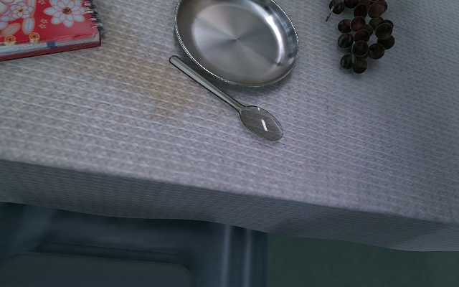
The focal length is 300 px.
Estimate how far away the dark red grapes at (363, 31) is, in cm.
34.7
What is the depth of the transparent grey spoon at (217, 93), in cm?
29.1
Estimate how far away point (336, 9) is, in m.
0.389
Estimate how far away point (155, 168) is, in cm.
24.8
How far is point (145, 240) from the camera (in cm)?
55.1
